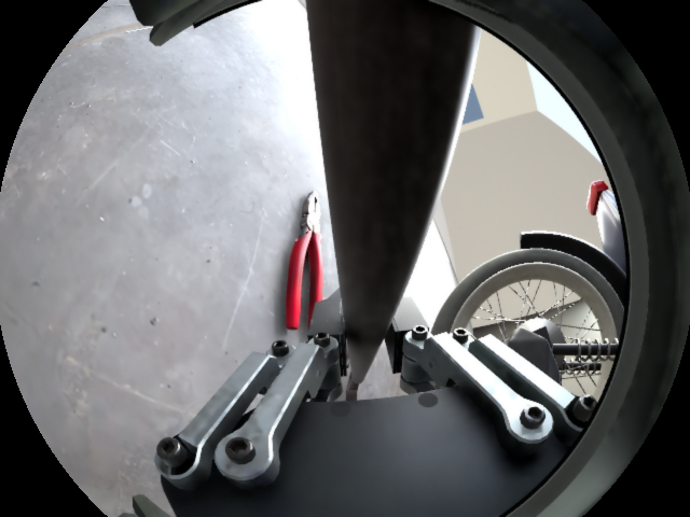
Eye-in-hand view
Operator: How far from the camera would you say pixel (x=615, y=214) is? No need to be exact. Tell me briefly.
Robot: Looks like 14 inches.
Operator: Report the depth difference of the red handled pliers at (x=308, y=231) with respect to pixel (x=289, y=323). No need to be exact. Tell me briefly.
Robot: Approximately 3 inches.
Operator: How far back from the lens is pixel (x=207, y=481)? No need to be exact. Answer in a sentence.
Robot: Pixel (x=207, y=481) sits about 1 inch away.
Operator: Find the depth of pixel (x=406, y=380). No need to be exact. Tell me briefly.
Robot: Around 3 inches.
